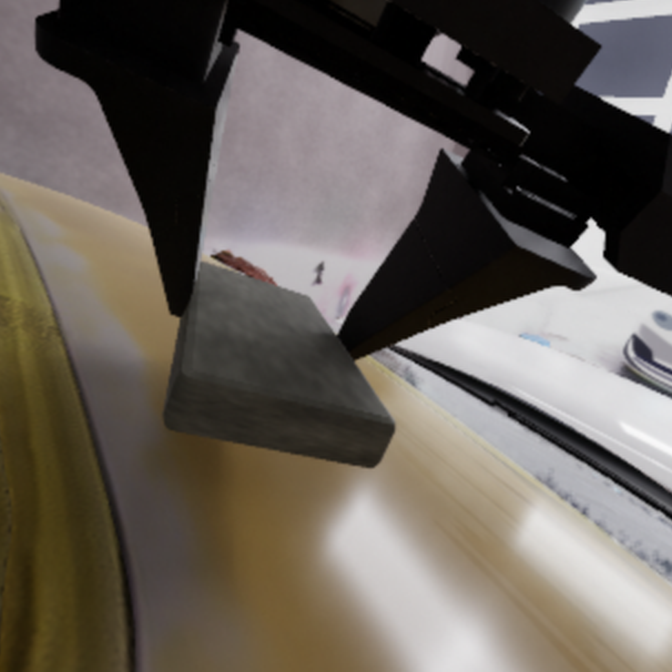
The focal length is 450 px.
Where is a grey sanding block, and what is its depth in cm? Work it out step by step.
Location: (280, 369)
Endpoints: (175, 344), (367, 381)
Size in pixels = sqrt((367 - 175)^2 + (381 - 344)^2) = 196 px
Real size: about 5.1 cm
Distance from the camera = focal length * real size / size in pixels = 450 * 5.1 / 196 = 11.7 cm
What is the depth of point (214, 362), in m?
0.097
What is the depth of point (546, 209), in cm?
11.0
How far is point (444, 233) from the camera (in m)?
0.123
